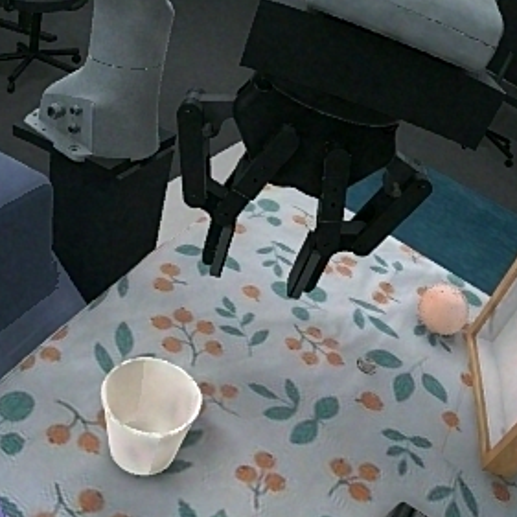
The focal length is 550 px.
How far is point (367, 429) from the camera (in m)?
0.549
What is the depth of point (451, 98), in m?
0.170
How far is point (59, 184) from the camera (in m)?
0.809
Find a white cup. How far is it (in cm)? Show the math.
Location: (137, 396)
Endpoints: (101, 390), (183, 436)
Size in pixels = sqrt((183 - 101)**2 + (436 - 390)**2) = 94 px
Actual size ~ 7.1 cm
Depth = focal length * actual size / size in pixels = 550 * 7.1 / 94 = 41.5 cm
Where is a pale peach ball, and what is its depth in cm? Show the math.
Location: (448, 311)
Endpoints: (426, 292), (461, 327)
Size in pixels = sqrt((461 - 426)**2 + (327 - 292)**2) = 49 px
Actual size ~ 6.2 cm
Depth = focal length * actual size / size in pixels = 550 * 6.2 / 49 = 69.6 cm
